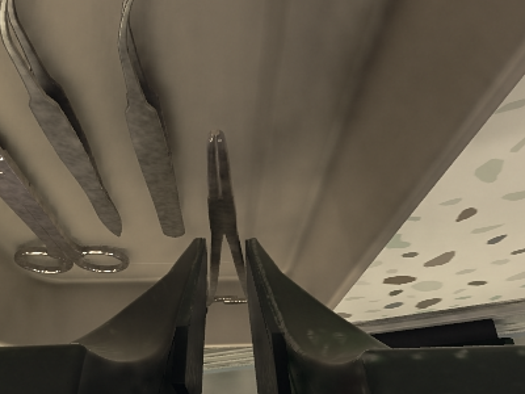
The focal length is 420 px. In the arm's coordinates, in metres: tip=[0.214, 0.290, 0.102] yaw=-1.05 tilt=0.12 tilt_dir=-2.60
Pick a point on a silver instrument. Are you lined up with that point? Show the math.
Silver instrument: at (155, 162)
Spot straight below the gripper: (226, 175)
Gap right in the picture: about -0.022 m
Gap up in the picture: about 0.016 m
Picture right, in the arm's axes = (cos(yaw), sin(yaw)) = (cos(-1.05), sin(-1.05)) = (0.498, -0.867)
Picture up, in the arm's axes = (-sin(yaw), cos(yaw)) = (0.867, 0.498)
Move = gap right * picture right + gap up * picture up = -0.022 * (0.498, -0.867) + 0.016 * (0.867, 0.498) = (0.003, 0.027) m
New position = tip + move = (0.214, 0.290) + (0.003, 0.027) = (0.217, 0.317) m
Length of the move = sqrt(0.003^2 + 0.027^2) = 0.027 m
Lined up (within 0.02 m)? 0.027 >= 0.02, so no
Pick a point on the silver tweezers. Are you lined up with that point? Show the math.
Silver tweezers: at (88, 176)
Spot straight below the gripper: (226, 175)
Gap right in the picture: about -0.046 m
Gap up in the picture: about 0.008 m
Picture right, in the arm's axes = (cos(yaw), sin(yaw)) = (cos(-1.05), sin(-1.05)) = (0.498, -0.867)
Picture up, in the arm's axes = (-sin(yaw), cos(yaw)) = (0.867, 0.498)
Move = gap right * picture right + gap up * picture up = -0.046 * (0.498, -0.867) + 0.008 * (0.867, 0.498) = (-0.016, 0.044) m
New position = tip + move = (0.214, 0.290) + (-0.016, 0.044) = (0.198, 0.334) m
Length of the move = sqrt((-0.016)^2 + 0.044^2) = 0.047 m
Lined up (within 0.02 m)? 0.047 >= 0.02, so no
